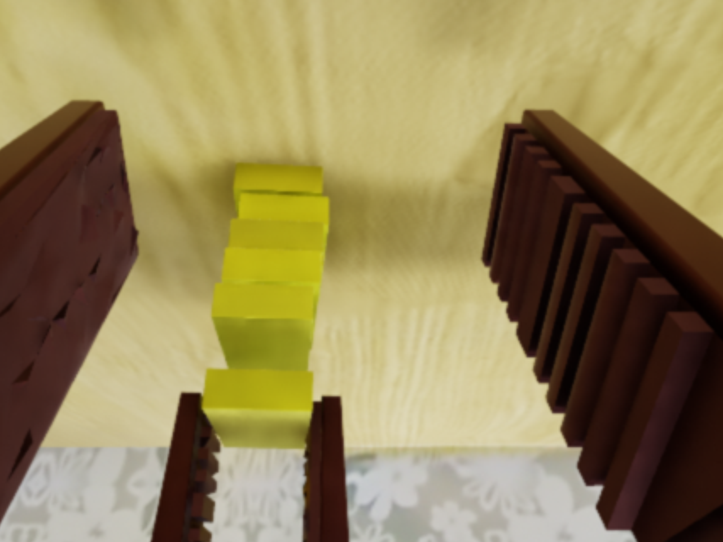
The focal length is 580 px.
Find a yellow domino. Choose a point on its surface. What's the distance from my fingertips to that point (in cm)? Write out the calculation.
Where the fingertips would meet: at (315, 187), depth ~ 7.7 cm
Yellow domino: at (271, 341), depth ~ 12.7 cm
Ahead = object depth - fingertip depth = 12.7 - 7.7 = 5.0 cm
Right of the fingertips ~ -1.1 cm
Down from the fingertips ~ 3.1 cm
Total distance = sqrt(ahead**2 + right**2 + down**2) = sqrt(5.0**2 + (-1.1)**2 + 3.1**2) = 6.0 cm
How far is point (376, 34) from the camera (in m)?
0.10
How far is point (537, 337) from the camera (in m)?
0.06
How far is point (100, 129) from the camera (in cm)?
6.5
